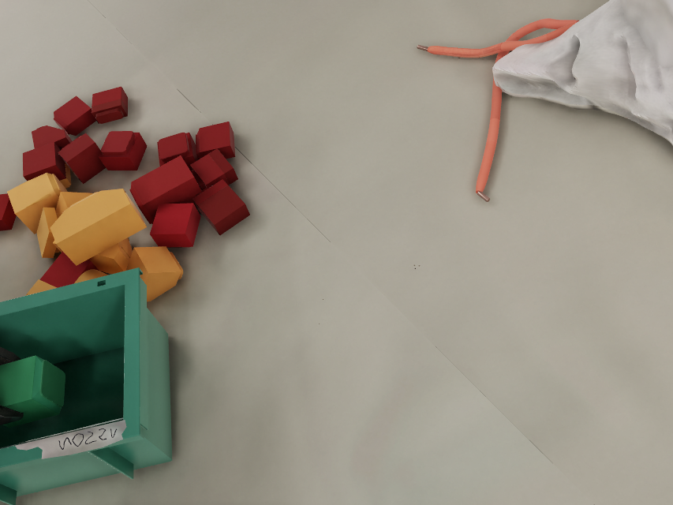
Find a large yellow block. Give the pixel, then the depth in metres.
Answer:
[79, 242], 0.494 metres

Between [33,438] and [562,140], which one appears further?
[562,140]

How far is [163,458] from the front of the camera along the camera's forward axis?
433 millimetres

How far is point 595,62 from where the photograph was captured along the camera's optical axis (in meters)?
0.51

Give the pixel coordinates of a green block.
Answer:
(28, 387)

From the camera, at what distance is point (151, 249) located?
0.52 metres

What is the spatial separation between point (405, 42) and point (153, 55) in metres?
0.27

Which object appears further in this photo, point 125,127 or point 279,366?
point 125,127

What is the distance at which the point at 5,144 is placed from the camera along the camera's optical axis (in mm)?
656

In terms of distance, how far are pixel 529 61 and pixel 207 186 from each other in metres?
0.29

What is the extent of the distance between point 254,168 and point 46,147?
7.80 inches

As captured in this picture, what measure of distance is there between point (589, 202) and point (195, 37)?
1.475ft

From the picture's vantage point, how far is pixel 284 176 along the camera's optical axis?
0.57 meters

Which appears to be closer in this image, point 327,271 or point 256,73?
point 327,271

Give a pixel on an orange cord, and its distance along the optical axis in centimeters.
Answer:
(496, 47), 59.2 centimeters

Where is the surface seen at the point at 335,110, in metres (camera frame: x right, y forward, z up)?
(-0.001, 0.603, 0.133)

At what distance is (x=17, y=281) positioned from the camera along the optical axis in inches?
21.73

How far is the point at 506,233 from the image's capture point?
49.8 cm

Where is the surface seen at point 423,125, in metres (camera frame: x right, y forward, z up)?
(0.077, 0.574, 0.113)

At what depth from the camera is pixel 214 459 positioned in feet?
1.43

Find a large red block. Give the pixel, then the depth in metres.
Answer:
(172, 183), 0.541 metres
